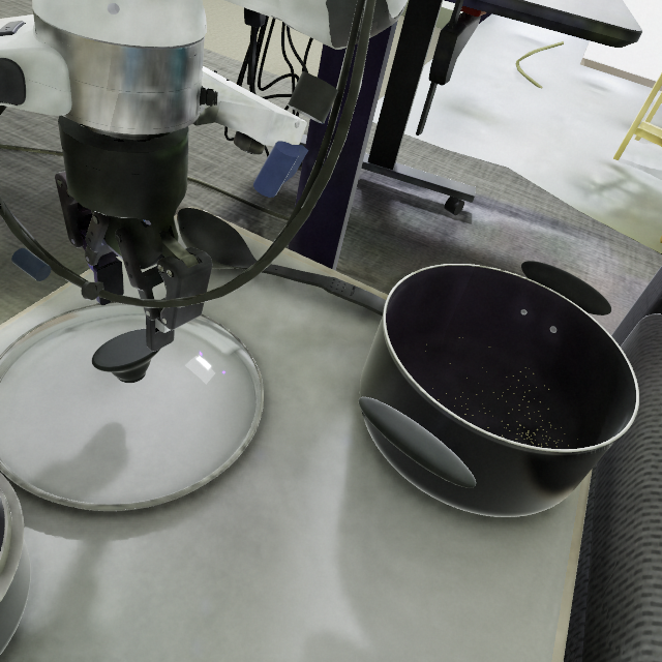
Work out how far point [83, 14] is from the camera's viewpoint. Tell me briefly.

Roughly 27 cm from the viewpoint.

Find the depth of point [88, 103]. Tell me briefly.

30 cm from the camera.

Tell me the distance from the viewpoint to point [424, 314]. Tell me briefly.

About 60 cm from the camera.

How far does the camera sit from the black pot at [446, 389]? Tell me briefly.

59 cm or so.

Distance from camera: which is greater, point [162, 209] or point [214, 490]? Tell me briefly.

That would be point [214, 490].

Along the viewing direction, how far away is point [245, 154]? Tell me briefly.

I'd estimate 184 cm.

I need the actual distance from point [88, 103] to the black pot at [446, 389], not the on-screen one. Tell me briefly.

They're about 42 cm apart.

